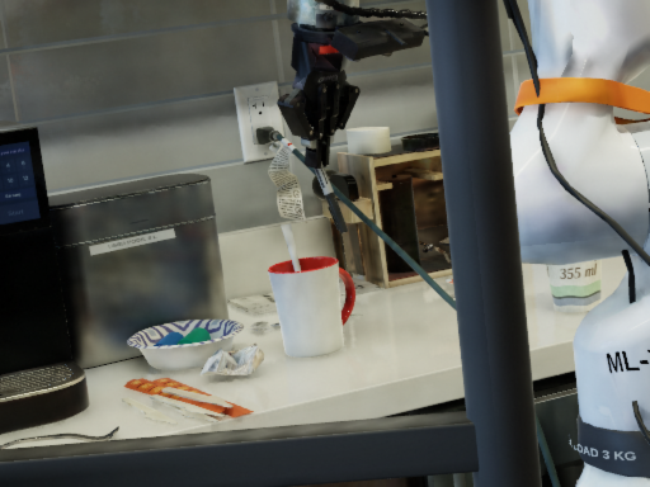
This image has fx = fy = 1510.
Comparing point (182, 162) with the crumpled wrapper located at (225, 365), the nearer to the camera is the crumpled wrapper located at (225, 365).
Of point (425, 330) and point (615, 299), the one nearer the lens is point (615, 299).
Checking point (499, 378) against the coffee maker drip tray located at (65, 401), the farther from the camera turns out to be the coffee maker drip tray located at (65, 401).
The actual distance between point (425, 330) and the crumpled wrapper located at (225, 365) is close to 0.9 feet.
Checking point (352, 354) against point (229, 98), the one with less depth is point (352, 354).
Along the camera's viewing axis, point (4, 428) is 5.6 feet out.
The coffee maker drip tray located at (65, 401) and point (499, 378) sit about 3.3 feet from each other.
